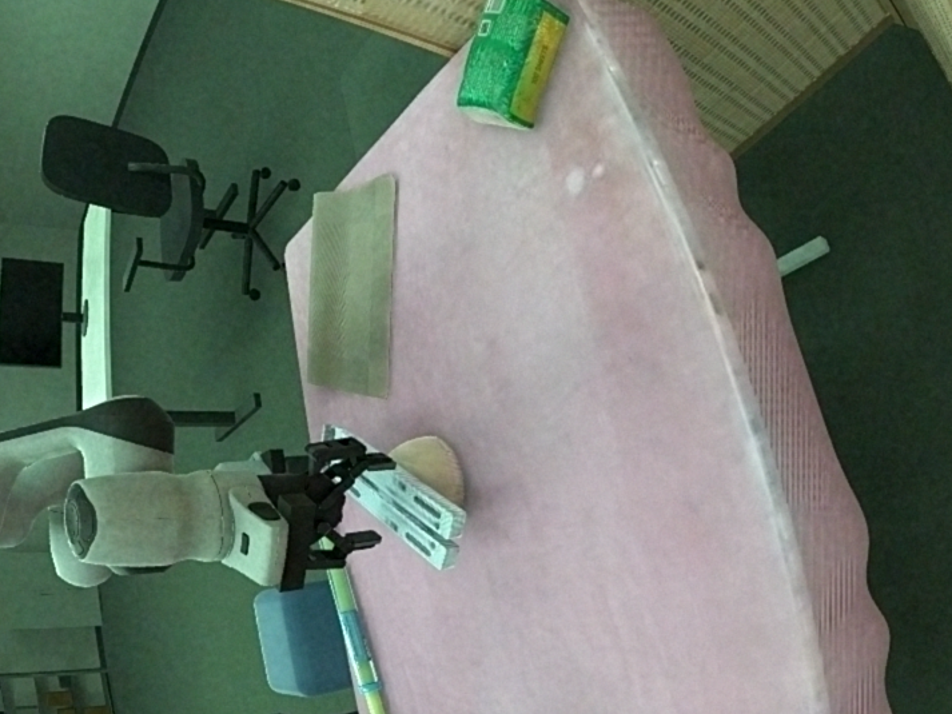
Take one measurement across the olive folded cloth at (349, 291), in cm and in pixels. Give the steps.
True size ≈ 30.8 cm
Opposite edges: (346, 393), (353, 187)
Apparent size = √((353 - 346)² + (393 - 187)²) = 206 px
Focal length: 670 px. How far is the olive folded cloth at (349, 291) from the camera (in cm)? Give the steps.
Distance = focal length · true size / apparent size = 670 · 30.8 / 206 = 100.2 cm
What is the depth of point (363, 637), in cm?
87.0
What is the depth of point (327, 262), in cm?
101.9
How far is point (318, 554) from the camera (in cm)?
67.8
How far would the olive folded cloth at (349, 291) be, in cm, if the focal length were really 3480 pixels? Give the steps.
Distance = focal length · true size / apparent size = 3480 · 30.8 / 206 = 520.3 cm
